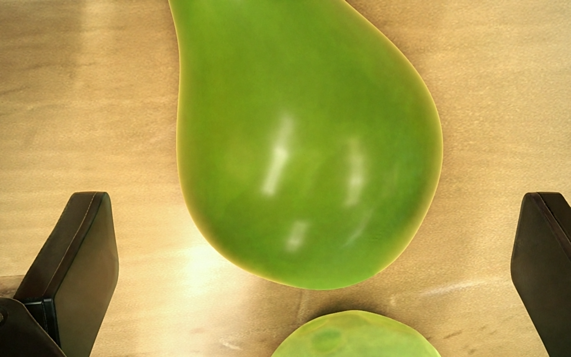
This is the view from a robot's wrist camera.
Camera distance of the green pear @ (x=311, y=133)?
13.5 cm

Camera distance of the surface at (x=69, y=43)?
18.7 cm

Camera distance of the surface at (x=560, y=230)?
12.4 cm

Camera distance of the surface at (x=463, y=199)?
21.2 cm

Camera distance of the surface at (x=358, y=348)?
19.2 cm

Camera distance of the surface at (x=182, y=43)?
15.6 cm

